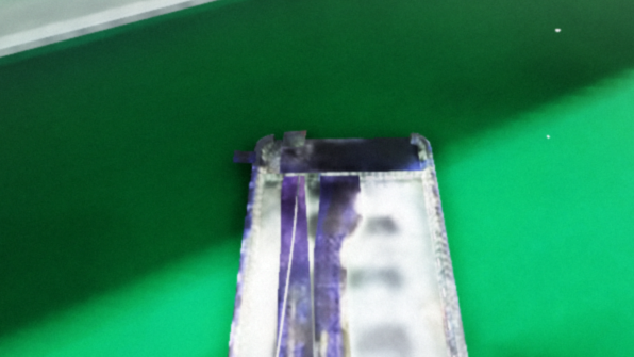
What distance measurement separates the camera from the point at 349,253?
139mm

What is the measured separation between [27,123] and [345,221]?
0.155 meters

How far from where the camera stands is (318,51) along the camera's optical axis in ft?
0.662

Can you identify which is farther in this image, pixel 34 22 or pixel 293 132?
pixel 34 22

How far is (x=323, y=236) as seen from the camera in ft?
0.468

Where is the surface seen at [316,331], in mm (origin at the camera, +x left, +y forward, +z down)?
(0, 126, 50)

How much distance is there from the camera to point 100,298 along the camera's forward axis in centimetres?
14.2

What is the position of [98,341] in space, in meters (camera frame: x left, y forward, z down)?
(0.072, 0.134, 0.054)

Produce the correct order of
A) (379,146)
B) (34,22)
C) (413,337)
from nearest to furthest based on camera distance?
(413,337)
(379,146)
(34,22)

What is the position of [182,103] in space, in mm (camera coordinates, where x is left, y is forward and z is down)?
(64, 187, -36)

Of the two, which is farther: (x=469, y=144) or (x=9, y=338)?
(x=469, y=144)

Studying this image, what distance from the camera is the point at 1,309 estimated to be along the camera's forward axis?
0.466 feet

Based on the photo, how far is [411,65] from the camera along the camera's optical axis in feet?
0.634

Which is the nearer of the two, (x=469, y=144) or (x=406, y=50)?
(x=469, y=144)

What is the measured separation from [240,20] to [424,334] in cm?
18.7

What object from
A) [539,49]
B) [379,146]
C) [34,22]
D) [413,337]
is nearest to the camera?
[413,337]

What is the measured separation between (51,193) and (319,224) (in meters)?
0.112

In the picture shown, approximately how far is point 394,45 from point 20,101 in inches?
7.35

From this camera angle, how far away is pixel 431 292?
130 millimetres

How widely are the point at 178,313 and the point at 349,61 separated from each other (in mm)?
140

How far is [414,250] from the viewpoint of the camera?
0.453 ft

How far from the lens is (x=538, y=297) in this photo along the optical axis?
0.428 ft

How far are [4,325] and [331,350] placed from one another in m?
0.111
